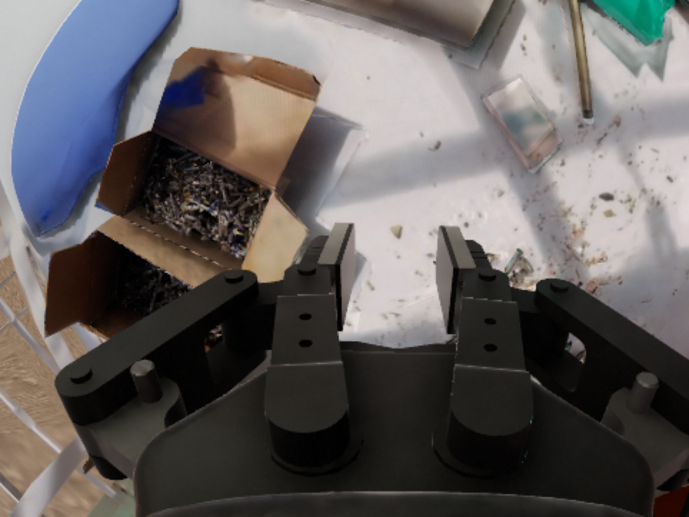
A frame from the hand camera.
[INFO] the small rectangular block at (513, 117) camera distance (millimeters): 245
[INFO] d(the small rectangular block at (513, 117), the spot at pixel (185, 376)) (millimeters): 233
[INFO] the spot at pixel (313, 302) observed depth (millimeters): 92
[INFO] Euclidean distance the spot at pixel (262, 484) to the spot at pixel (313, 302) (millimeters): 42
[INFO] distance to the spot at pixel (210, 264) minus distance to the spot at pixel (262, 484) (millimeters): 220
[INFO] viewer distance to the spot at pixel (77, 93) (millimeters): 253
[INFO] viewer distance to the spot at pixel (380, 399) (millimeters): 73
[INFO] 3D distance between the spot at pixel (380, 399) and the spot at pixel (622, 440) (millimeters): 42
